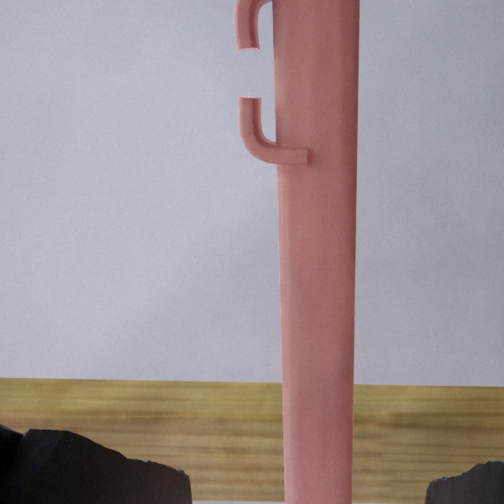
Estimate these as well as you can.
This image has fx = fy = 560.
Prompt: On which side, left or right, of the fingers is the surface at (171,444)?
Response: left

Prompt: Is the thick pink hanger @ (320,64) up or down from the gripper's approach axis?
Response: up

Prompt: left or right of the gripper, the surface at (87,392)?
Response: left

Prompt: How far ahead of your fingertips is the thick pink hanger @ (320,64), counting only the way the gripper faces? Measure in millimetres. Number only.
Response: 23

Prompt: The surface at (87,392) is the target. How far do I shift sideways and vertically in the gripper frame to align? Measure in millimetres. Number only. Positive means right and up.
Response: (-76, -30)

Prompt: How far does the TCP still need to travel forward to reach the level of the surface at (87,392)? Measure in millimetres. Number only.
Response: 75

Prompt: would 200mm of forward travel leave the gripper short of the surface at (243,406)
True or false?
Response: False.

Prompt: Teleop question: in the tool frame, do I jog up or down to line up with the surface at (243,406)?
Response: down

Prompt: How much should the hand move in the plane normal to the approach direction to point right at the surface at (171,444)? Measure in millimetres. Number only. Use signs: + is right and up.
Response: (-48, -47)

